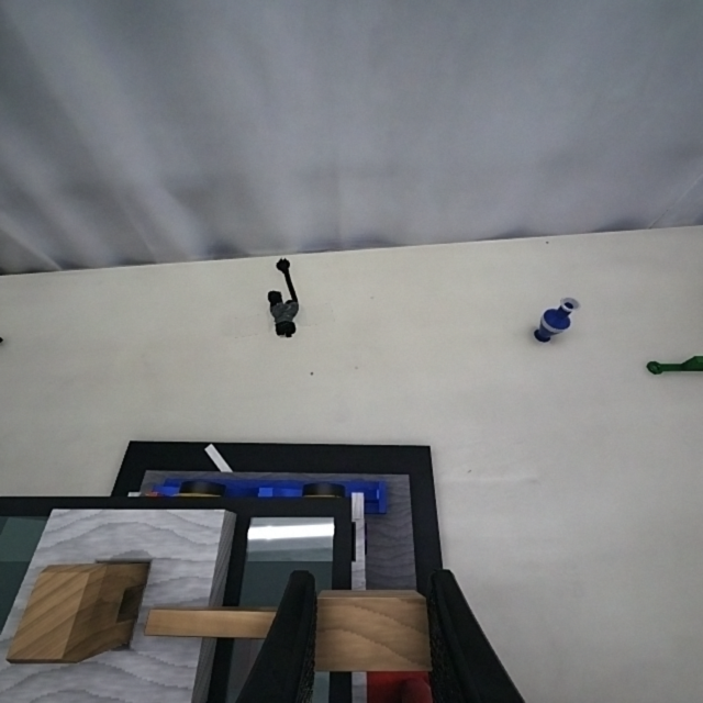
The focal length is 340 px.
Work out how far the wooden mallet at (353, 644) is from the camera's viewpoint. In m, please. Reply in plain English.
The z-distance from the camera to the wooden mallet at (353, 644) is 0.081m.
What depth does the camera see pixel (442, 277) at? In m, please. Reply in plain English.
From where the picture was taken, pixel (442, 277) is about 0.462m away.
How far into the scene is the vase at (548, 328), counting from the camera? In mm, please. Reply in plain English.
The depth of the vase at (548, 328) is 382mm.
